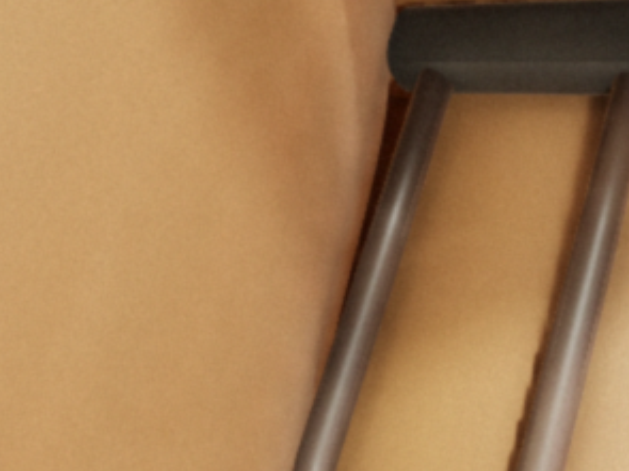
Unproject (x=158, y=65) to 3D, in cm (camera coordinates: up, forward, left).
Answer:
(4.9, 31.7, 4.5)

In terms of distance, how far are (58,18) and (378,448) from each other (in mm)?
241

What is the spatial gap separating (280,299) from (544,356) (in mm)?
106

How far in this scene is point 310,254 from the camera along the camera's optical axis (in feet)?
1.366

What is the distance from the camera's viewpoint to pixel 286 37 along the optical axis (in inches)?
14.53

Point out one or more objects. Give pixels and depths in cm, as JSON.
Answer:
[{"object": "dark u-shaped bar", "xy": [615, 33], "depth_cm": 43.9}]

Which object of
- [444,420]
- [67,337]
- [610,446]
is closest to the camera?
[67,337]

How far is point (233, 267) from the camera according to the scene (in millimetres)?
360

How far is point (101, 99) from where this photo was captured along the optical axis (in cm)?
30.1

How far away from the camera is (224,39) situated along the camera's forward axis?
1.114 feet

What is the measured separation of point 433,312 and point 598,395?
0.270 feet

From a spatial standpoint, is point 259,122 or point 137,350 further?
point 259,122

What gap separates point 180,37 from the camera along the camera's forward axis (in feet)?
1.059

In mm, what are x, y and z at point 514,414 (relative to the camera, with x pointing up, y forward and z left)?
(-71, 426, -80)

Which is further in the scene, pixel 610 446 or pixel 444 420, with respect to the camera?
pixel 444 420

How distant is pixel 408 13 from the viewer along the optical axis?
20.12 inches

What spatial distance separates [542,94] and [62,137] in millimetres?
257

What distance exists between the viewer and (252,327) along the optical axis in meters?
0.376
